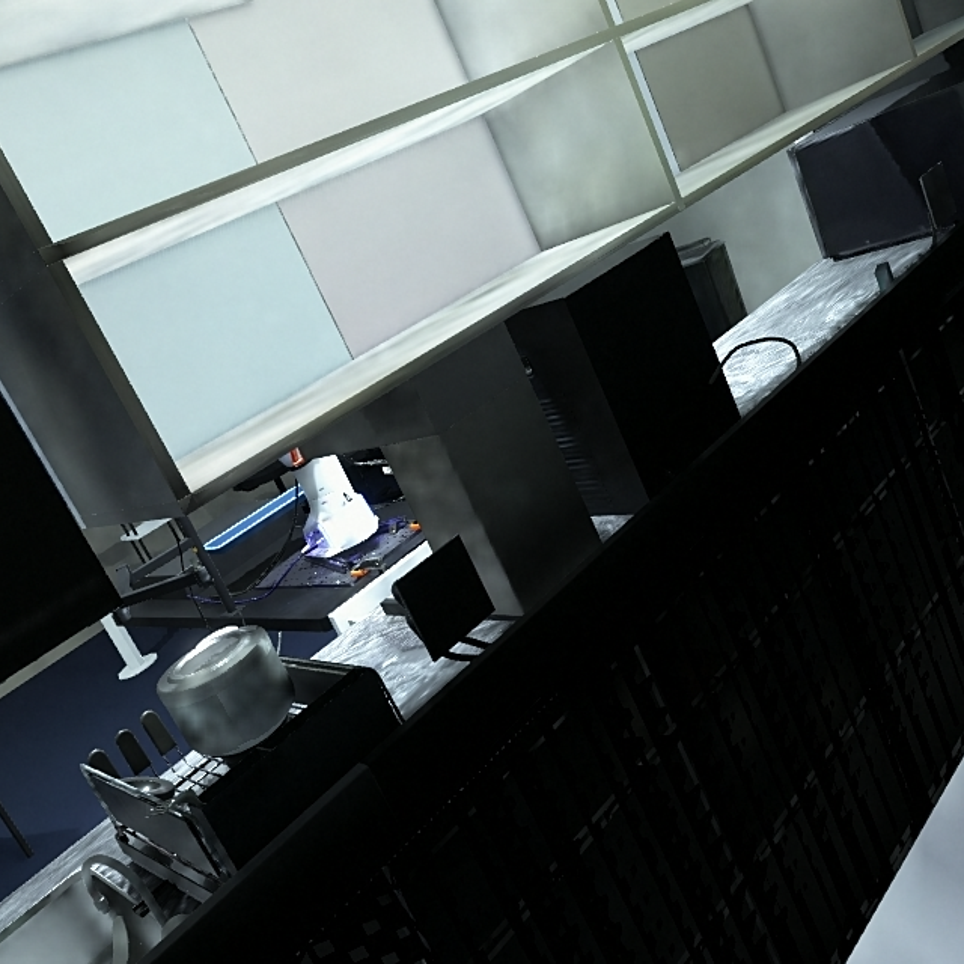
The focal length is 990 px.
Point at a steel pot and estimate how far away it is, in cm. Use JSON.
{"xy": [246, 678], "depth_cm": 128.2}
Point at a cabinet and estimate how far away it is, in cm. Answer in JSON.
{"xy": [559, 154], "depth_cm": 168.6}
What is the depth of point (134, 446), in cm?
103.3
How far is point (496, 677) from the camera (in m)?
1.276
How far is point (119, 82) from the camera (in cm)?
135.1
